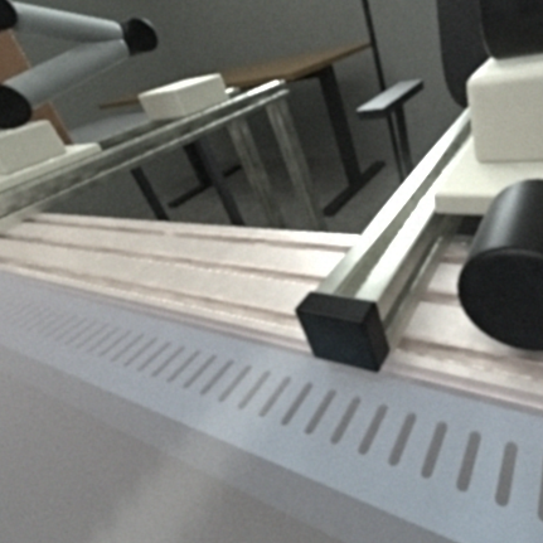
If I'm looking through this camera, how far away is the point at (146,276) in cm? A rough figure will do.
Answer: 30 cm.
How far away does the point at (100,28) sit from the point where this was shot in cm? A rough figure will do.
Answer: 58 cm.
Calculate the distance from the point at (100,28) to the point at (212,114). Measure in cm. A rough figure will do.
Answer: 17 cm.
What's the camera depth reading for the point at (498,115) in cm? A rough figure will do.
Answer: 15 cm.
